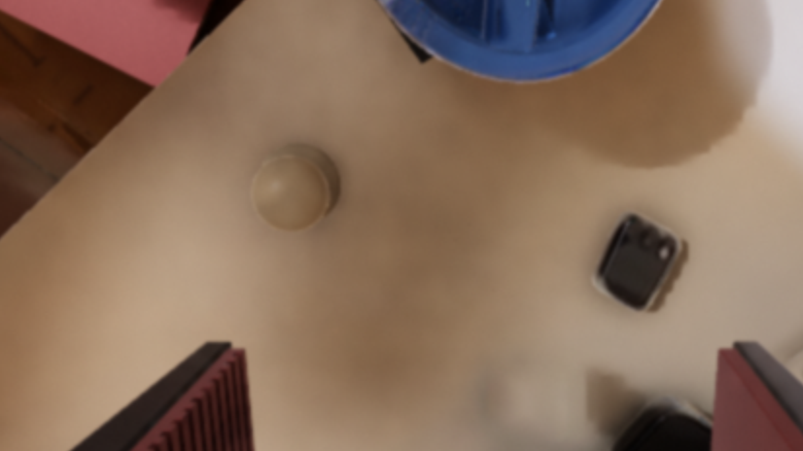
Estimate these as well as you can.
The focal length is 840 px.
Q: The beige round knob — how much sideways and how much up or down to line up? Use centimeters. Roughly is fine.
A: 7 cm to the left and 2 cm up to line up with the beige round knob.
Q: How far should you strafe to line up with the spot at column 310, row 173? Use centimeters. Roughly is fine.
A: 6 cm to the left, approximately.
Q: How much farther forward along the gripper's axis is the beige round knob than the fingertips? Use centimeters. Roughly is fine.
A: Approx. 12 cm.
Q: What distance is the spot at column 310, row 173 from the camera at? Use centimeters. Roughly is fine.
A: It's roughly 28 cm from the lens.
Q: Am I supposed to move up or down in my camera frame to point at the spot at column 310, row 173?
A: Needs to go up.
